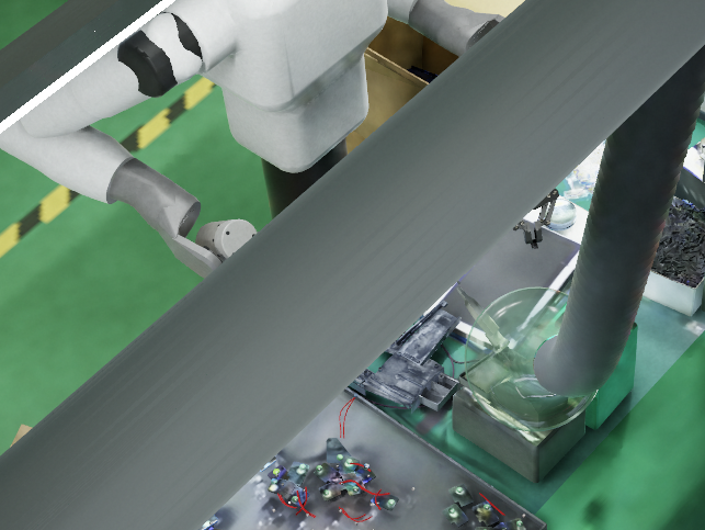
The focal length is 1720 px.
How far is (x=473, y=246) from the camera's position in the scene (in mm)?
1189

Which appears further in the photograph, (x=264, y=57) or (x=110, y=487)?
(x=264, y=57)

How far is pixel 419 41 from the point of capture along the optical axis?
133.70 inches

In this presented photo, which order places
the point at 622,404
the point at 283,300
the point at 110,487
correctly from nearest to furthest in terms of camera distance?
the point at 110,487 < the point at 283,300 < the point at 622,404

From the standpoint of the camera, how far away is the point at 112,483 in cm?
103.2

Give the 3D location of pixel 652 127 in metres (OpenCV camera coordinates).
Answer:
(0.264, -0.120, 1.510)

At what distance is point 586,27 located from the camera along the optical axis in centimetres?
124.9

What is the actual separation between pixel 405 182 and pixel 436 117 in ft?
0.20

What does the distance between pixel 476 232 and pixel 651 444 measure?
1263 mm

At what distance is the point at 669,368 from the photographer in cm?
245.8

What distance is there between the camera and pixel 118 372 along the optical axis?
107.8cm

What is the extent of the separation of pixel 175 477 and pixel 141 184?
129.7 cm

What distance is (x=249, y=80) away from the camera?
2264 mm

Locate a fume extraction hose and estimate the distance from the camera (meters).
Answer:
[604, 254], 1.679 meters

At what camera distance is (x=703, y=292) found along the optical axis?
8.171 feet

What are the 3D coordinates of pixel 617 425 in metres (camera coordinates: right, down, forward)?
(0.370, 0.223, 2.401)

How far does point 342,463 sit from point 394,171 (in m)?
1.26

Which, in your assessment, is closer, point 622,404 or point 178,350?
point 178,350
